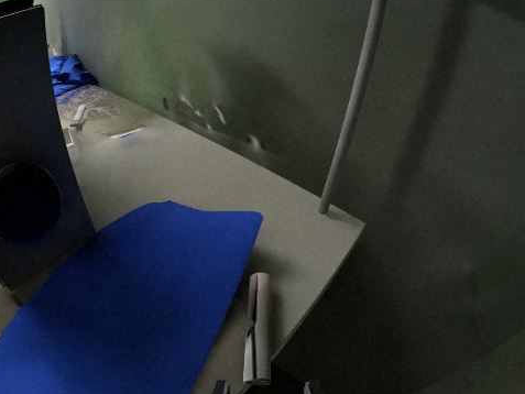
- left or right of the gripper, the black disc at x=31, y=203?
= left
- How much further along its pointing direction must the tool tip go to reach the level of the black disc at x=31, y=203 in centimeters? A rough figure will do.
= 5
- Which of the spot at pixel x=51, y=275 and the rolled sheet at x=256, y=307 is closer to the fingertips of the robot arm?
= rolled sheet at x=256, y=307
